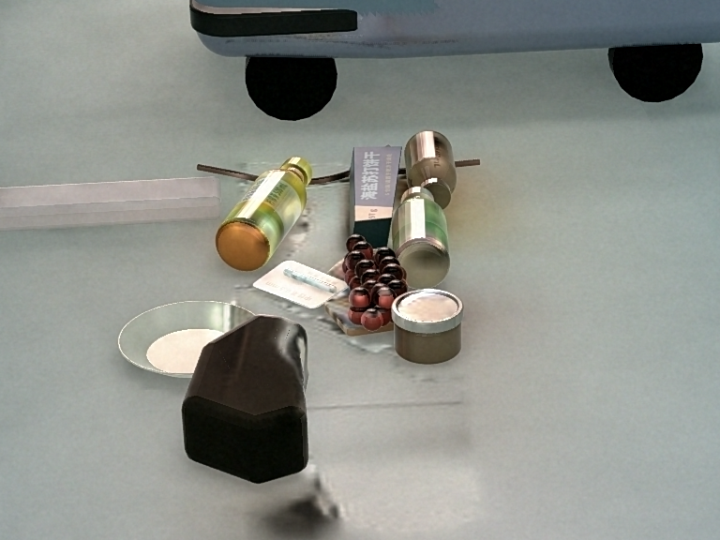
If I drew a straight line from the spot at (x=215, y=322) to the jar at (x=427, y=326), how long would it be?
24 centimetres
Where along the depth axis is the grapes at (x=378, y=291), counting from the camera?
188 centimetres
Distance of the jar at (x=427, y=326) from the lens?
181 centimetres
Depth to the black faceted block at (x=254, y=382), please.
168 centimetres
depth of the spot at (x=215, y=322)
191 centimetres
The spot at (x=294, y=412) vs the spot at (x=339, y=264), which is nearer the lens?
The spot at (x=294, y=412)
